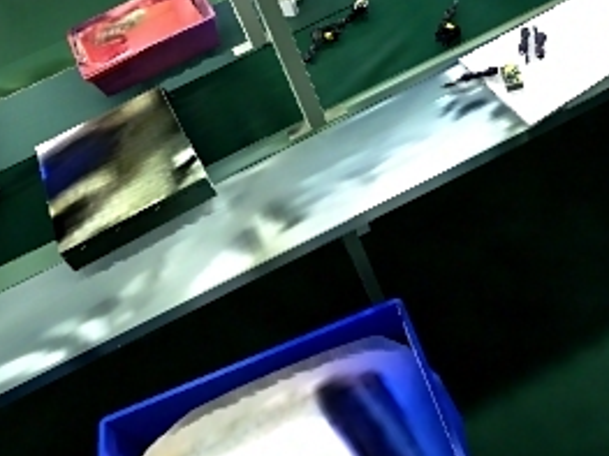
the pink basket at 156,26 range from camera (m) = 2.19
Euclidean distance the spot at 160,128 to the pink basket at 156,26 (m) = 0.57
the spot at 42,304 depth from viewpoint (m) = 1.59
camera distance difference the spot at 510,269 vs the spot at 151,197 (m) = 0.59
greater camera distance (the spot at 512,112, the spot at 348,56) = spot at 348,56
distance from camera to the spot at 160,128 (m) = 1.77
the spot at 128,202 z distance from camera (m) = 1.62
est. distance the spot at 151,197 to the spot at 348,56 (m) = 0.63
